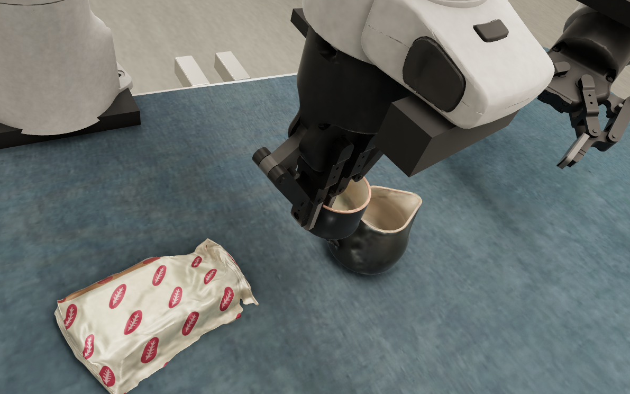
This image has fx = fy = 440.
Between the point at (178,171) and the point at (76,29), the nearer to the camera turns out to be the point at (76,29).
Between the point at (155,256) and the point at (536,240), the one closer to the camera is the point at (155,256).
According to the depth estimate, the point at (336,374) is 15.9 inches from the camera.
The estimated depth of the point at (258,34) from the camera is 84.6 inches.
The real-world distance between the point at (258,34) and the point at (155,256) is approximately 75.3 inches.
